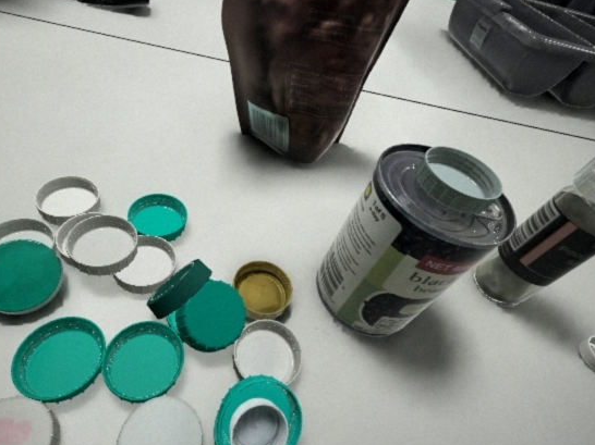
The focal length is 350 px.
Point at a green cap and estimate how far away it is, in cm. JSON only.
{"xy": [4, 270], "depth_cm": 19.3}
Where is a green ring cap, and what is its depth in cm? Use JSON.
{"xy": [269, 388], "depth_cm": 17.7}
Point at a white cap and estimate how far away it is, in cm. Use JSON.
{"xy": [75, 196], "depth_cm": 25.9}
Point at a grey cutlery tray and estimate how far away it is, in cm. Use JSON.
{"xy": [510, 22], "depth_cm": 55.8}
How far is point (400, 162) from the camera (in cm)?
19.8
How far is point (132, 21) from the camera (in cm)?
48.0
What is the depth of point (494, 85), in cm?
63.2
